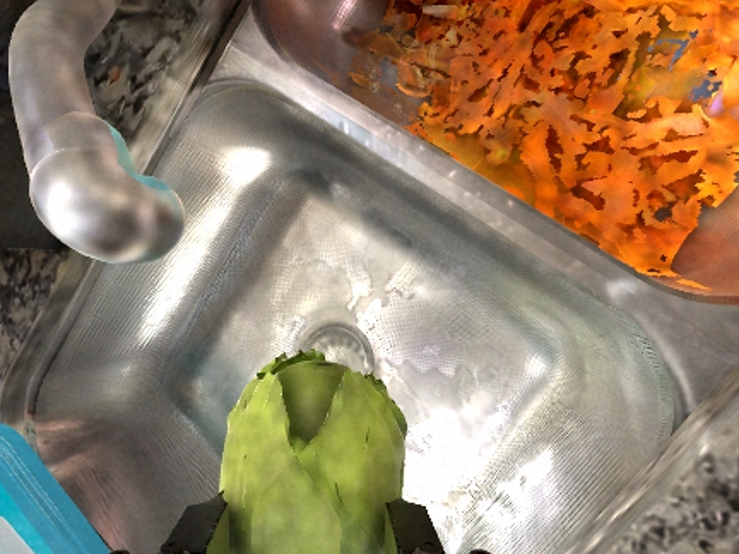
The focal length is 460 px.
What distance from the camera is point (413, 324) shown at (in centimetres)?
40.8

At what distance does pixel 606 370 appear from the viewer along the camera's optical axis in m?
0.327

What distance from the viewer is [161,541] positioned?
34.0cm

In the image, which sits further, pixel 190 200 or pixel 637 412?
pixel 190 200

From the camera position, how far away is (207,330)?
455 mm

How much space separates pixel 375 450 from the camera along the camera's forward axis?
0.507 ft

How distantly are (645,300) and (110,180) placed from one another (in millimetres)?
236

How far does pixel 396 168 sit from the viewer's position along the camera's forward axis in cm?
26.6

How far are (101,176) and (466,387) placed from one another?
34.4 centimetres

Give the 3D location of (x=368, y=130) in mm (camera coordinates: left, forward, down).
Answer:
(2, 269, -85)

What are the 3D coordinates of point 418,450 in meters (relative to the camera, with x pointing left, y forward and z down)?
(-0.040, 0.407, 0.150)

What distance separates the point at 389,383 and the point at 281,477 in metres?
0.276

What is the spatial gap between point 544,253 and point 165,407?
1.273ft

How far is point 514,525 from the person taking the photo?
32.7cm

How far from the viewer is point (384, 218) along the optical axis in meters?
0.403

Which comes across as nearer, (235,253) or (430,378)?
(430,378)

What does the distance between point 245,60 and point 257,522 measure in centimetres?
26.3

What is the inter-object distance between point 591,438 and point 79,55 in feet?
1.112

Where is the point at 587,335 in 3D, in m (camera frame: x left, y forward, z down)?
(-0.152, 0.343, 0.041)

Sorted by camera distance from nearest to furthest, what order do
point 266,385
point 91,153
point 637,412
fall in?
point 91,153 → point 266,385 → point 637,412

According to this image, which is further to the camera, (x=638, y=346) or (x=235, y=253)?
(x=235, y=253)

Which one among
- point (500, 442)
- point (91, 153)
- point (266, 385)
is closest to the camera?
point (91, 153)

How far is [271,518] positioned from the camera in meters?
0.144
